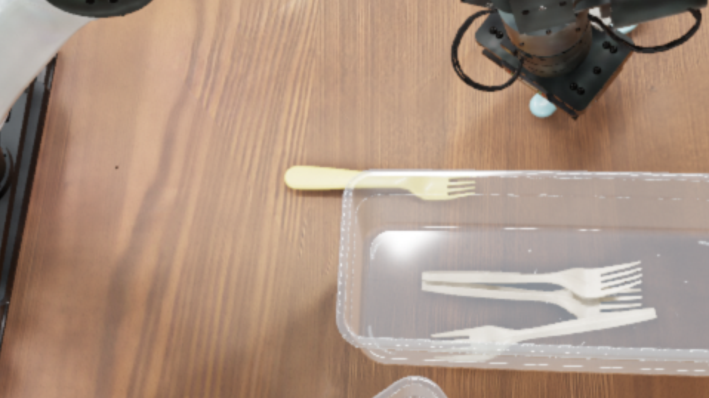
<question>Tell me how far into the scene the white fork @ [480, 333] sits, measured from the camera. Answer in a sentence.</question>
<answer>Its depth is about 78.2 centimetres.</answer>
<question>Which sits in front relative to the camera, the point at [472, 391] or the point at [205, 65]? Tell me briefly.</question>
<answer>the point at [472, 391]</answer>
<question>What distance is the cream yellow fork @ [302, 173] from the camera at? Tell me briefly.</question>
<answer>About 83.8 centimetres from the camera.</answer>
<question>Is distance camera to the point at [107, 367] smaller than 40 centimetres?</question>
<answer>no</answer>
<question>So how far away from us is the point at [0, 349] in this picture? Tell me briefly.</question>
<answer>Looks like 80.7 centimetres.</answer>
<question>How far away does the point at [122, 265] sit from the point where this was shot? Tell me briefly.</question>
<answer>Roughly 82.7 centimetres.</answer>
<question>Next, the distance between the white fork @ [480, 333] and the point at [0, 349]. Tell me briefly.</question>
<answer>roughly 38.8 centimetres</answer>
